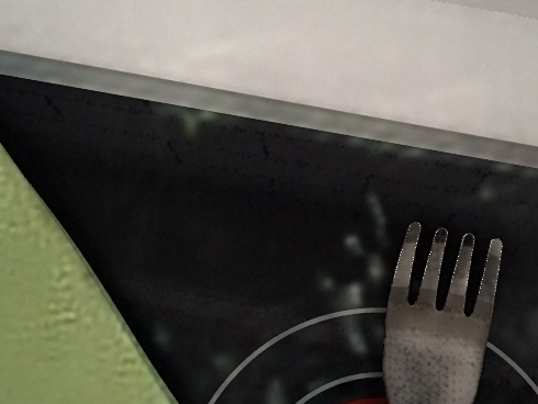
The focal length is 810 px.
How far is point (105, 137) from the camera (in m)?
0.198
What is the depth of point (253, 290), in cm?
19.0
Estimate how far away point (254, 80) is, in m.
0.208
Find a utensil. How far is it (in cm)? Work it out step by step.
Pixel: (424, 383)
Edges: (385, 319), (488, 336)
Size in pixels = √((488 − 385)² + (336 − 319)²) = 104 px
Actual size ≈ 2.4 cm
Depth = focal length × actual size ÷ size in pixels = 810 × 2.4 ÷ 104 = 18.7 cm
